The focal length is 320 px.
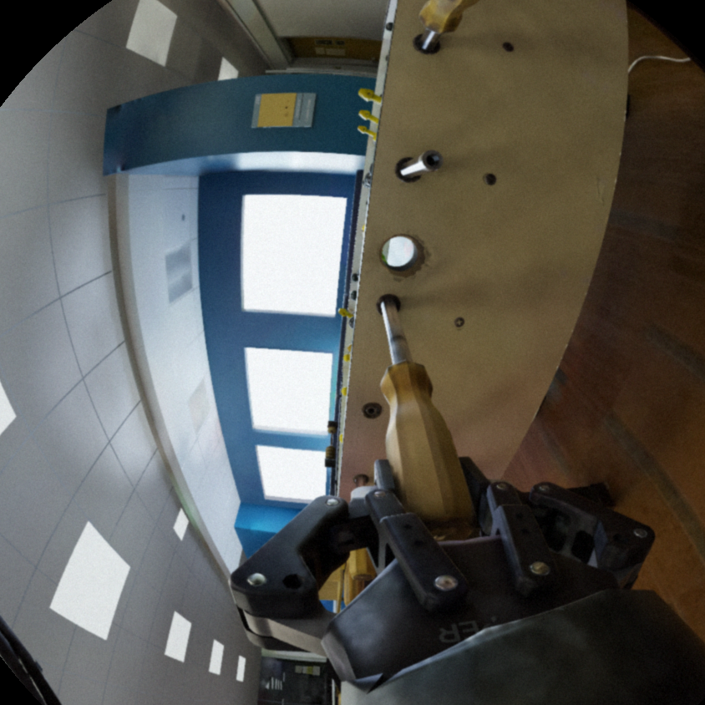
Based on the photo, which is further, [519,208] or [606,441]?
[606,441]

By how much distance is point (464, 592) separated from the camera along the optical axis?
5.4 centimetres

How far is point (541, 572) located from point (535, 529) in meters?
0.021

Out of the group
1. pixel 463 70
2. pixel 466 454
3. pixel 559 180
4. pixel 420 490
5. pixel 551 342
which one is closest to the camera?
pixel 420 490

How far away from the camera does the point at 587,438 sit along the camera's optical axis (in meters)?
0.864

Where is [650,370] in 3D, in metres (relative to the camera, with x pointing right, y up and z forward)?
(0.850, -0.027, 0.623)

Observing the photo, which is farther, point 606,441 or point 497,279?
point 606,441

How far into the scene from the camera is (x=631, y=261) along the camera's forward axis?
0.709 meters

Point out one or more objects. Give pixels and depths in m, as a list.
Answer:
- foosball rod [430,480]: 0.122 m

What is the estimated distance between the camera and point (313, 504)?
0.106 meters

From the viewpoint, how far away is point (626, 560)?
5.6 centimetres

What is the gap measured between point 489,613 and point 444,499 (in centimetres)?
6.1

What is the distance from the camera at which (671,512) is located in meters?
0.439

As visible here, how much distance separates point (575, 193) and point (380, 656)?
42.2cm

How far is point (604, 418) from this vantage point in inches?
31.41

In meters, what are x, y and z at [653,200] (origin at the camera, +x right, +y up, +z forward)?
(0.896, 0.501, 0.574)

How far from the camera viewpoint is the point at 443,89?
0.233 meters

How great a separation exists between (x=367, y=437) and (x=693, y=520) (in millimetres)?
854
